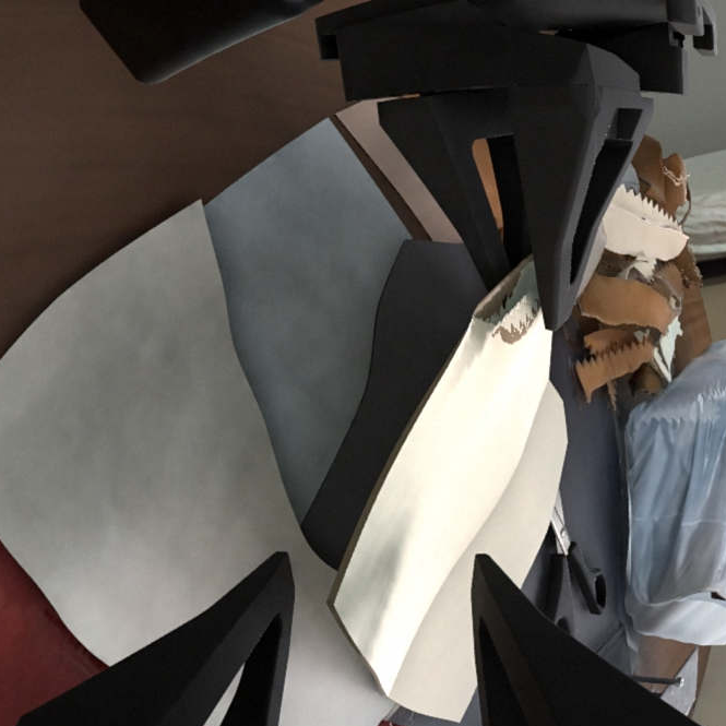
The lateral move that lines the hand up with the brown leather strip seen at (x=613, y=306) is 6 inches to the right.
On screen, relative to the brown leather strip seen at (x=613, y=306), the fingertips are lower.
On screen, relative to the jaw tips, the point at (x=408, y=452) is higher.
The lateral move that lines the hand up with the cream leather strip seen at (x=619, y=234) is 6 inches to the right.
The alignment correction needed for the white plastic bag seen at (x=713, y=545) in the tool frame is 8 inches to the right and 4 inches down.
